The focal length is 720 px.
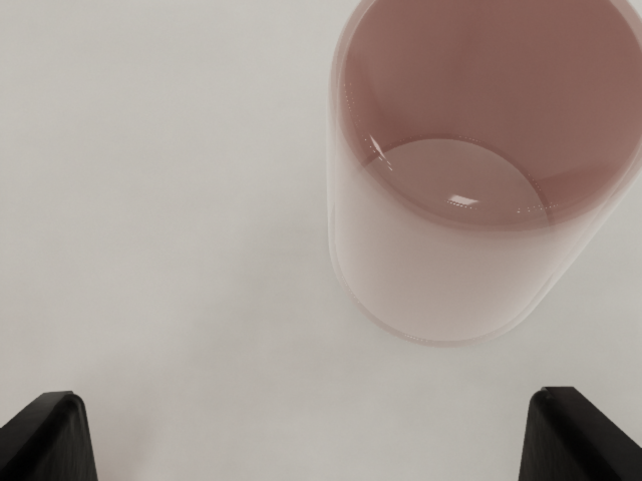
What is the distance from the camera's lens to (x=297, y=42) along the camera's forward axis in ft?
0.781

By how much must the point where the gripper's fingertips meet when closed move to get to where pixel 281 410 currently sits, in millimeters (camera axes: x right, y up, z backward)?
(-9, -19, -98)

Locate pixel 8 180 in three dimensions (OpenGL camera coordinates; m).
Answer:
(-0.098, 0.019, -0.227)

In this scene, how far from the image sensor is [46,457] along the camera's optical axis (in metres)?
0.084

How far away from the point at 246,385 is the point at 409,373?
46mm

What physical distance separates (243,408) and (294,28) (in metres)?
0.124

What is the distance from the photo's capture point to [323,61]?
235mm

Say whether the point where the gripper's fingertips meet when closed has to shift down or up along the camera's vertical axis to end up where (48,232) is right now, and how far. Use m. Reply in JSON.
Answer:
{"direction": "up", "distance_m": 0.031}

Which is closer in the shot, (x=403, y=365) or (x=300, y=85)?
(x=403, y=365)

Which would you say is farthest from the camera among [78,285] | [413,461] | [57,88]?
[57,88]

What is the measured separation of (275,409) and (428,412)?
4.2 cm

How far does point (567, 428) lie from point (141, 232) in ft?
0.521

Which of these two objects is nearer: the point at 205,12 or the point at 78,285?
the point at 78,285

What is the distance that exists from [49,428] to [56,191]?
15.1 cm

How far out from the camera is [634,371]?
200mm

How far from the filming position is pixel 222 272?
0.215 meters

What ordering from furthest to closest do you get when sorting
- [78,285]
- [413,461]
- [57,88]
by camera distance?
1. [57,88]
2. [78,285]
3. [413,461]

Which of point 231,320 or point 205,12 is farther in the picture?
point 205,12

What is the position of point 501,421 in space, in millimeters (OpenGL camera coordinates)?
(49, -49, -197)

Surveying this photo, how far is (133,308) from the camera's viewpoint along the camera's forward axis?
0.212 metres

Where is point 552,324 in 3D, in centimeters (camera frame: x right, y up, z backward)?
(6.6, -2.4, -20.5)

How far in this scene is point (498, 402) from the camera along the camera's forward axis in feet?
0.653

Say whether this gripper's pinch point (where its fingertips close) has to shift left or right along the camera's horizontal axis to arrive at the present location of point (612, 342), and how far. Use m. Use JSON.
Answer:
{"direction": "right", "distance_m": 0.083}

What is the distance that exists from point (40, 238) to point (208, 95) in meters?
0.069

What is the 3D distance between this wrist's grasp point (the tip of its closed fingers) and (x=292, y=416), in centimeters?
9.9

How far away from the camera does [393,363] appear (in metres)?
0.204

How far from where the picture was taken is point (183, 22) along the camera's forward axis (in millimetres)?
243
